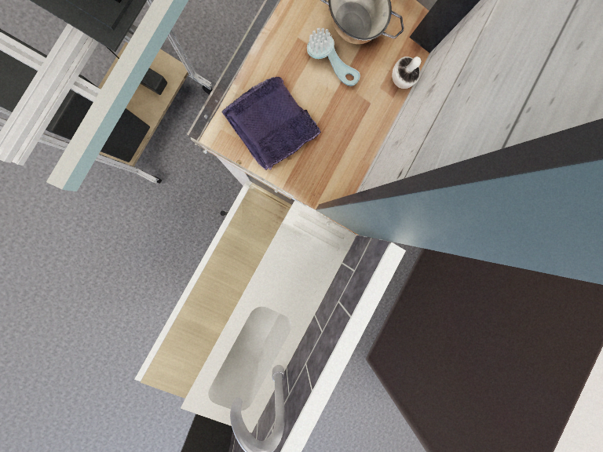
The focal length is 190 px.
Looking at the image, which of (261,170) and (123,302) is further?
(123,302)

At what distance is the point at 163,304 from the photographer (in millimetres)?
839

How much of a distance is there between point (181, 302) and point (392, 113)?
0.54m

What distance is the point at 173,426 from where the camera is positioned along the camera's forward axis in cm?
86.6

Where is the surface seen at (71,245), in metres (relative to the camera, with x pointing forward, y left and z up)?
(0.778, 0.938, -0.079)

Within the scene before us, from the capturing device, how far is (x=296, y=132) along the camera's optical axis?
0.961 feet

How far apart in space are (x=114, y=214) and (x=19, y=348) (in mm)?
643

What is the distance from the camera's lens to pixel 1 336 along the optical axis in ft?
2.48

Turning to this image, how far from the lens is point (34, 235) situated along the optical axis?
758 millimetres

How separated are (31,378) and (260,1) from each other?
186.5 cm

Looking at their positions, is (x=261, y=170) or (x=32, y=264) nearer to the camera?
(x=261, y=170)

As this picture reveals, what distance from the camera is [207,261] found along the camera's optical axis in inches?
15.81

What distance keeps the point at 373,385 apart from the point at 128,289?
4.182 feet

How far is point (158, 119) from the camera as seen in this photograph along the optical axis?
72.9cm

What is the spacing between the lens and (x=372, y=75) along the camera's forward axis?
318mm

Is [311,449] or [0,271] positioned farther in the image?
[311,449]

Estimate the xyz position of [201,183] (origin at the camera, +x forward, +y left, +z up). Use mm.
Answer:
(843, 443, 189)
